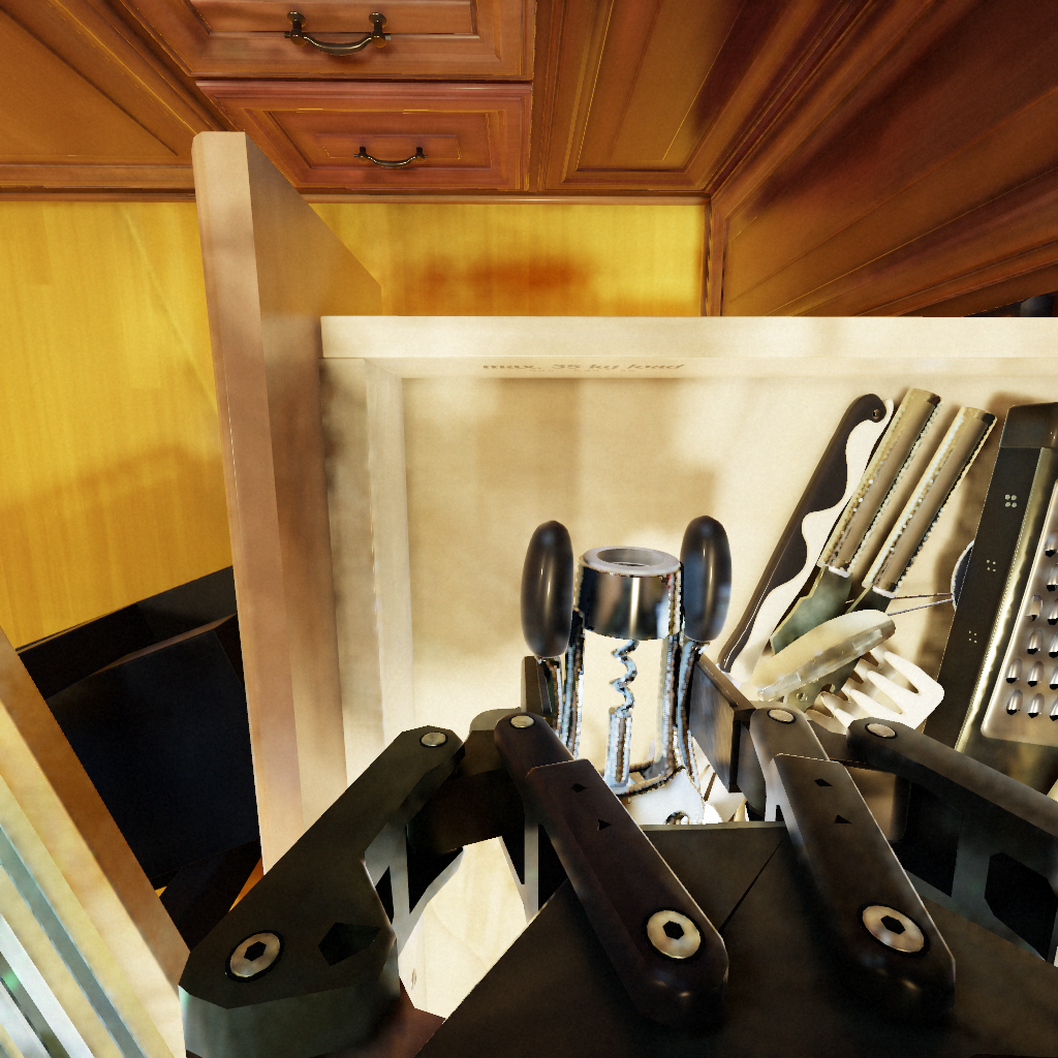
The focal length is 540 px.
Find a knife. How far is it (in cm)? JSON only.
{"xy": [858, 417], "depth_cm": 27.2}
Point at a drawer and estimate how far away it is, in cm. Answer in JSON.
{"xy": [303, 123], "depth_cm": 67.4}
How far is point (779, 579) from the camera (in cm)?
28.5
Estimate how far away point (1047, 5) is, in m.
0.313
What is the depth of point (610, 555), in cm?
15.0
